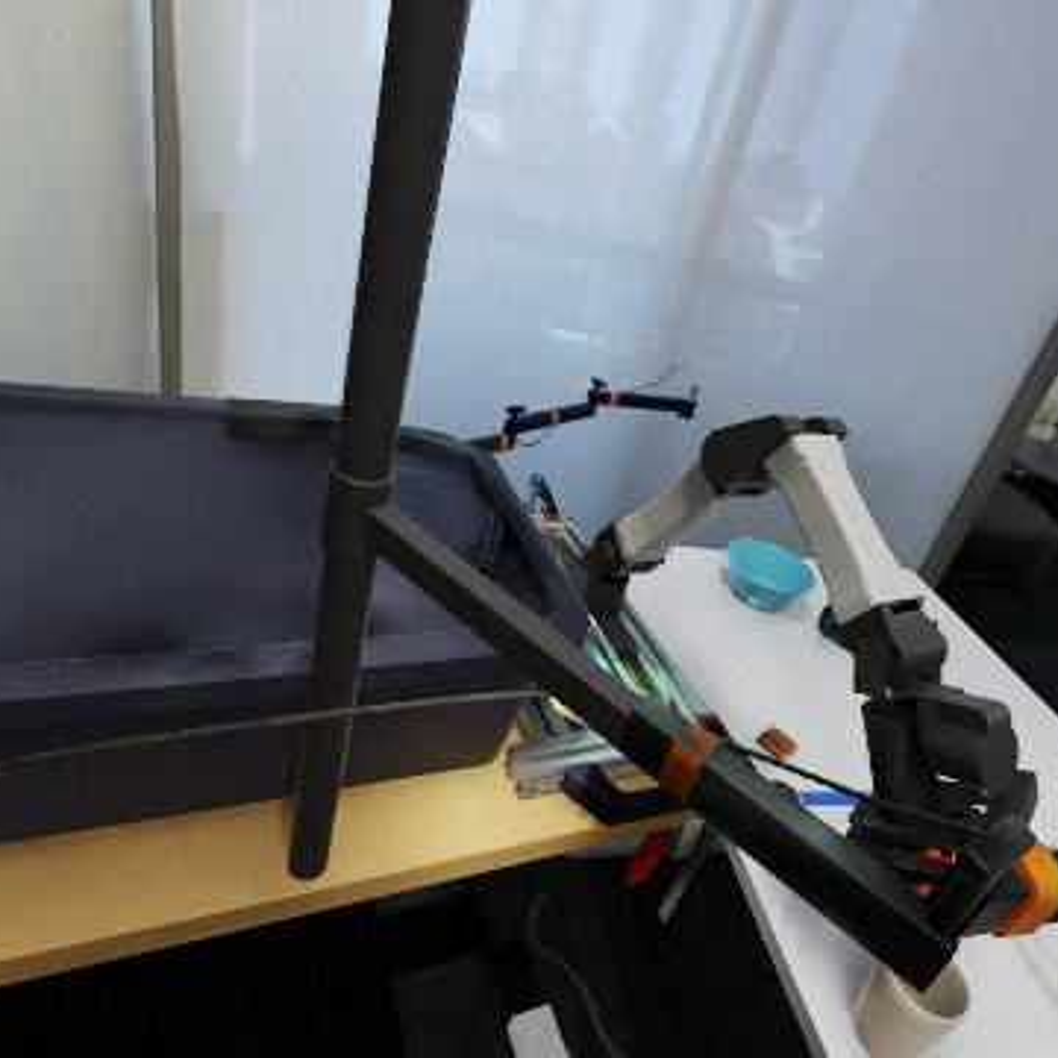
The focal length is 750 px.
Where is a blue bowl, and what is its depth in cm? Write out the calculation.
Location: (786, 577)
Opposite edges: (726, 557), (803, 596)
Span in the image = sqrt((803 - 726)**2 + (596 - 557)**2) = 86 px
True span ~ 16.8 cm
Depth = focal length * true span / span in the image = 750 * 16.8 / 86 = 146.5 cm
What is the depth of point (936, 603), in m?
1.58
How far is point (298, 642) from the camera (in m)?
0.62
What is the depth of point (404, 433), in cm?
97.6
